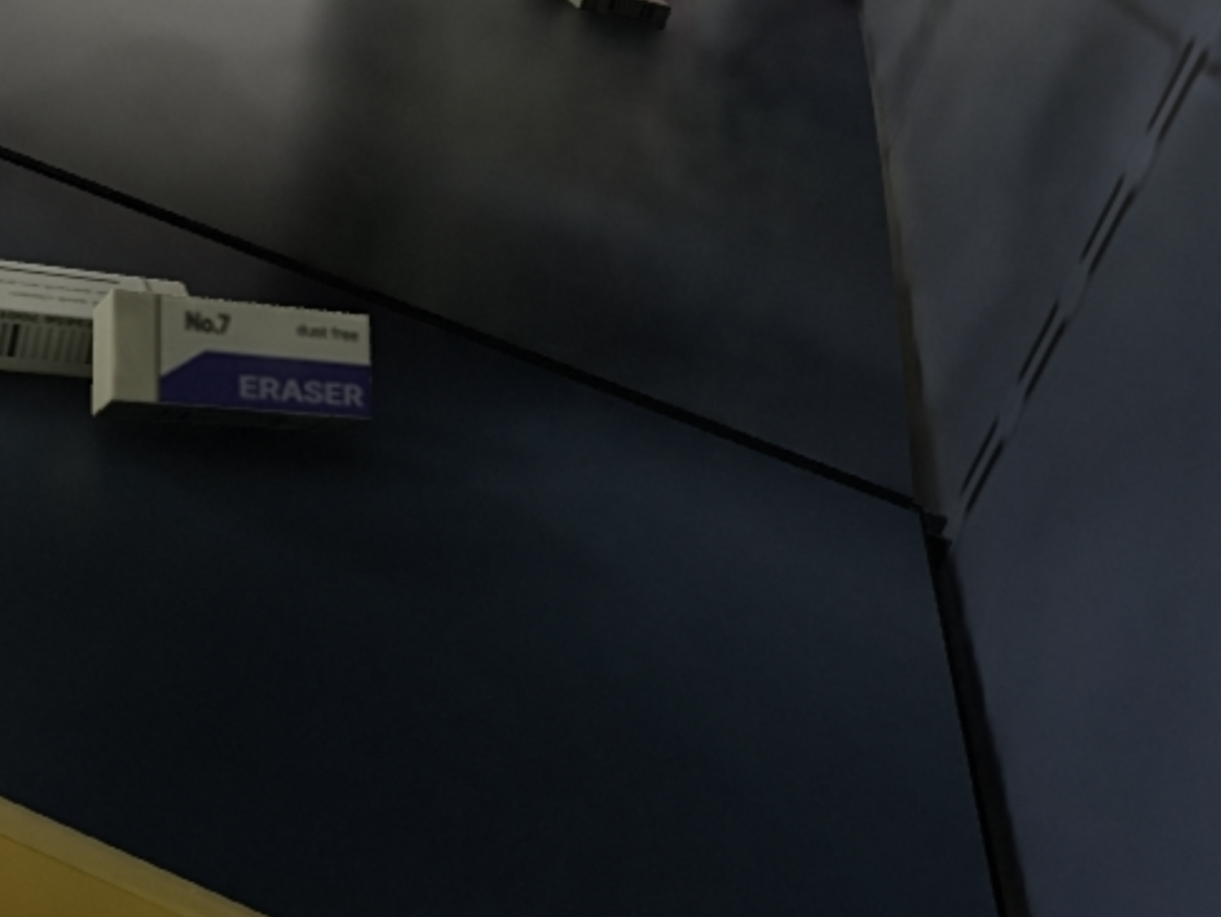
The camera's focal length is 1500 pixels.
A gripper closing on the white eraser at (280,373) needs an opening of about 0.019 m.
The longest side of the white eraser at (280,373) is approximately 0.043 m.
